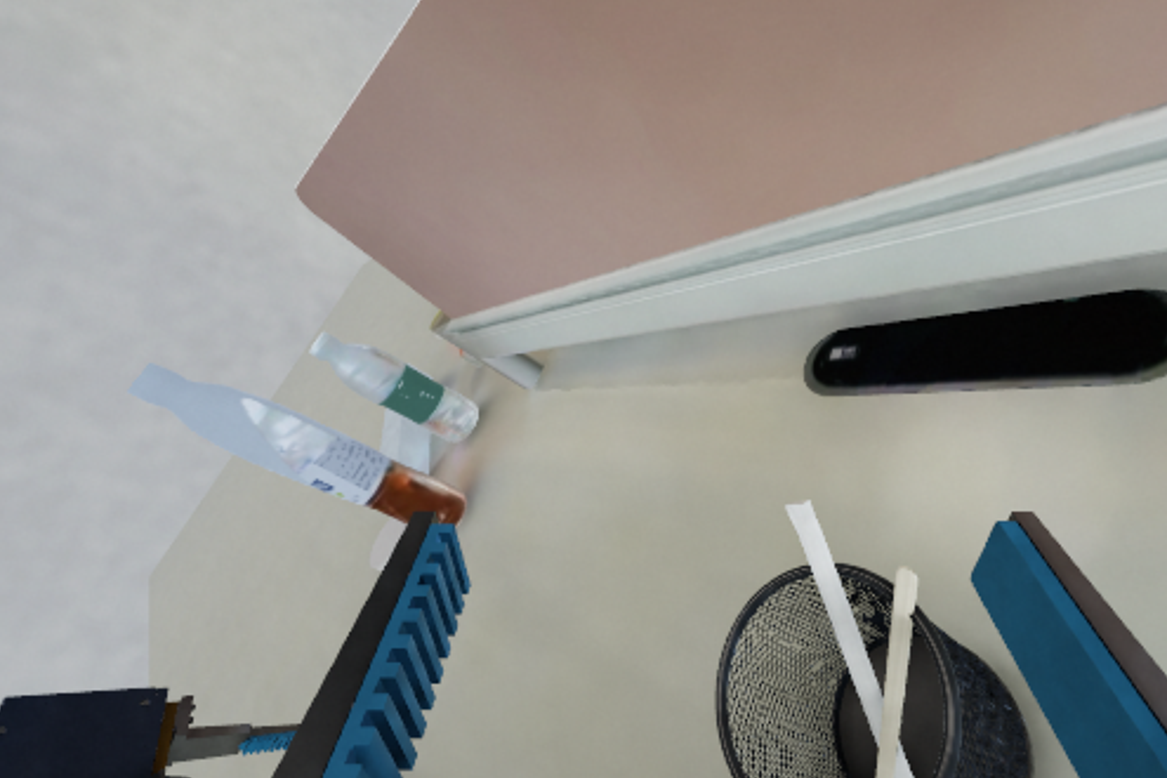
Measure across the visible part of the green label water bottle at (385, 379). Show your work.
Actual size ≈ 18.9 cm
Opposite edges: (334, 353), (475, 426)
Apparent size = √((475 − 334)² + (426 − 353)²) = 159 px
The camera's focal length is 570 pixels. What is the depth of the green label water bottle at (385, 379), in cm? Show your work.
Distance = focal length × actual size ÷ apparent size = 570 × 18.9 ÷ 159 = 67.8 cm
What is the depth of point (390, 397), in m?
0.70
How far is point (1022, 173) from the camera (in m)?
0.21
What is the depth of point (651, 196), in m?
0.33
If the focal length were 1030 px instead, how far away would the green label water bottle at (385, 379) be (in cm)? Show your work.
Distance = focal length × actual size ÷ apparent size = 1030 × 18.9 ÷ 159 = 122.4 cm
